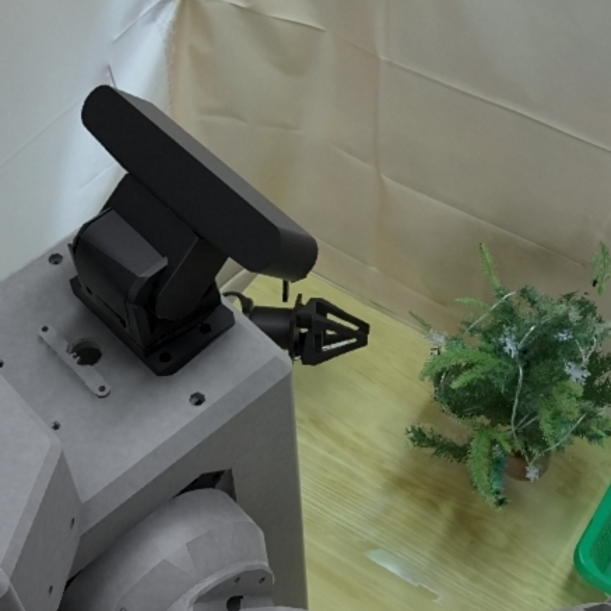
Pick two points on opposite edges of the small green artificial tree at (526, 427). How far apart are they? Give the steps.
Real span ~ 27.9 cm
Edges: (490, 508), (585, 298)
Apparent span = sqrt((585 - 490)**2 + (508 - 298)**2) = 230 px
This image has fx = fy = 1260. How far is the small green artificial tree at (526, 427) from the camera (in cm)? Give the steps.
Depth = focal length * real span / apparent span = 1260 * 27.9 / 230 = 152.8 cm
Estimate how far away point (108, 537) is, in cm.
73.8
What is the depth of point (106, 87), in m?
0.771
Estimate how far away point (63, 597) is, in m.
0.749
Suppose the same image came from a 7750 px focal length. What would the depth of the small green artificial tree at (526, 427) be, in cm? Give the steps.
Depth = focal length * real span / apparent span = 7750 * 27.9 / 230 = 940.1 cm
